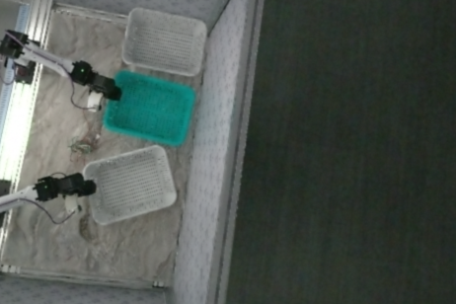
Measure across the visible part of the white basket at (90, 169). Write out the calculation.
Physical span ≈ 26.6 cm
Opposite edges: (121, 154), (138, 216)
Apparent span = √((138 - 121)² + (216 - 154)²) = 64 px
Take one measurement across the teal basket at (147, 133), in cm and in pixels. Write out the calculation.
Physical span ≈ 26.3 cm
Opposite edges: (142, 138), (156, 79)
Apparent span = √((156 - 142)² + (138 - 79)²) = 61 px
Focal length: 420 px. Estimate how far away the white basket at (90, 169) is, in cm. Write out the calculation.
Distance = focal length · physical span / apparent span = 420 · 26.6 / 64 = 174.6 cm
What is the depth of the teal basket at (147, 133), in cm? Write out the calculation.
Distance = focal length · physical span / apparent span = 420 · 26.3 / 61 = 181.1 cm
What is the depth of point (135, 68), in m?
1.954
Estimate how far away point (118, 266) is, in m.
1.835
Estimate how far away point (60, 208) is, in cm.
182.7
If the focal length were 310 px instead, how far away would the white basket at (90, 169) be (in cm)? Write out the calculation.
Distance = focal length · physical span / apparent span = 310 · 26.6 / 64 = 128.8 cm
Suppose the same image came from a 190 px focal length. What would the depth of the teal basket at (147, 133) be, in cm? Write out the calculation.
Distance = focal length · physical span / apparent span = 190 · 26.3 / 61 = 81.9 cm
